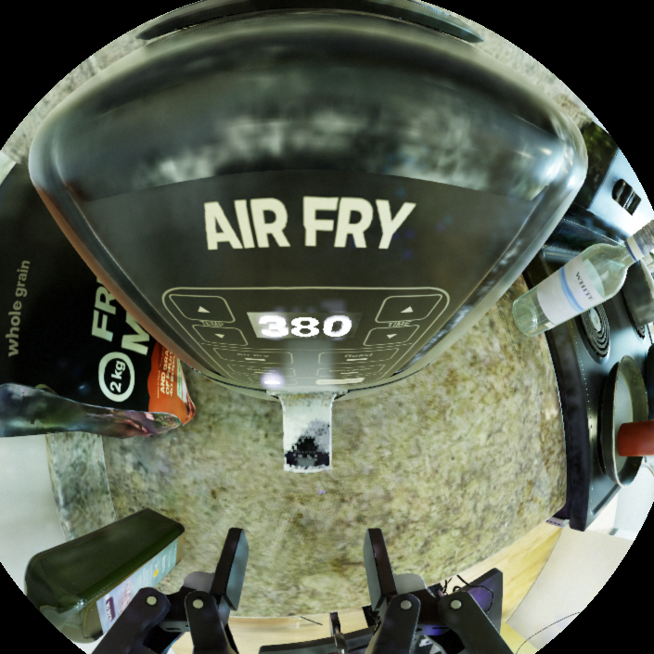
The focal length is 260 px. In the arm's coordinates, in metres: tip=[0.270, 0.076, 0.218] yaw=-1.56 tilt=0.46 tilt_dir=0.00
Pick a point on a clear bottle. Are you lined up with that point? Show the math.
Clear bottle: at (534, 309)
Going straight down, the gripper lands at: (306, 466)
Error right in the image ≈ 0.359 m
Error up in the image ≈ 0.205 m
Image right, in the arm's axes = (cos(yaw), sin(yaw)) = (cos(-1.56), sin(-1.56)) = (0.011, -1.000)
Image up, in the arm's axes = (-sin(yaw), cos(yaw)) = (1.000, 0.011)
Move = error right × image right + error up × image up = 0.359 × (0.011, -1.000) + 0.205 × (1.000, 0.011) = (0.209, -0.357) m
Target = tip + move = (0.270, 0.076) + (0.209, -0.357) = (0.479, -0.281) m
Length of the move = √(0.209² + (-0.357)²) = 0.414 m
Lined up (within 0.02 m)? 0.414 ≥ 0.02, so no
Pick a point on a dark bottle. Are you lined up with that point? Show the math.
Dark bottle: at (148, 555)
Going straight down, the gripper lands at: (306, 466)
Error right in the image ≈ -0.168 m
Error up in the image ≈ -0.103 m
Image right, in the arm's axes = (cos(yaw), sin(yaw)) = (cos(-1.56), sin(-1.56)) = (0.011, -1.000)
Image up, in the arm's axes = (-sin(yaw), cos(yaw)) = (1.000, 0.011)
Move = error right × image right + error up × image up = -0.168 × (0.011, -1.000) + (-0.103) × (1.000, 0.011) = (-0.105, 0.167) m
Target = tip + move = (0.270, 0.076) + (-0.105, 0.167) = (0.165, 0.243) m
Length of the move = √((-0.105)² + 0.167²) = 0.197 m
Lined up (within 0.02 m)? 0.197 ≥ 0.02, so no
